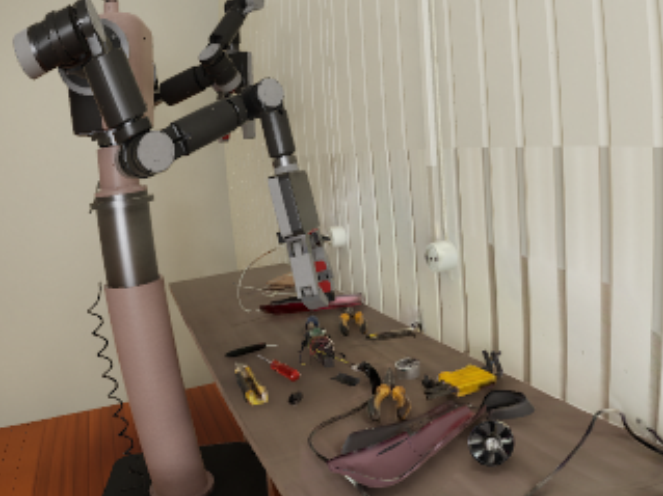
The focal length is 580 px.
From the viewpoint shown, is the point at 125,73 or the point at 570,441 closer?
the point at 570,441

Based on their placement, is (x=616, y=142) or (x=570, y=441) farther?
(x=570, y=441)

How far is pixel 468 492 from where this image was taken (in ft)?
1.897

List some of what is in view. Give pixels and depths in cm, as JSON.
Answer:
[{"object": "motor", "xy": [493, 449], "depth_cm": 61.0}, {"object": "long housing shell", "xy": [458, 420], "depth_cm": 73.6}]

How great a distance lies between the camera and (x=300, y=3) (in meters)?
1.538

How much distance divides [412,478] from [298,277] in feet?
1.522

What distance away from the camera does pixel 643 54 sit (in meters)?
0.542

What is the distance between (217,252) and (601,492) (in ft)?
8.073

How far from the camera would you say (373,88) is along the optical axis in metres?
1.178

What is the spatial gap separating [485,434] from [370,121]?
768 mm

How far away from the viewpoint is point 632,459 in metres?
0.571

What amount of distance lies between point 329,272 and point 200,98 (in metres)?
1.847

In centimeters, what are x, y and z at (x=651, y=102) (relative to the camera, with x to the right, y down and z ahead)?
(34.1, -16.3, 54.4)

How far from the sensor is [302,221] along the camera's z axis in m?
1.011

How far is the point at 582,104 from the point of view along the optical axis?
2.111 ft

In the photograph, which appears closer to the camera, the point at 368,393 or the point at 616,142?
the point at 616,142

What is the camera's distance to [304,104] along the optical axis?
1.603 metres

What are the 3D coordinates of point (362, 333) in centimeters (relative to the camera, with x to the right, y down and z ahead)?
(6.0, 16.9, 114.2)
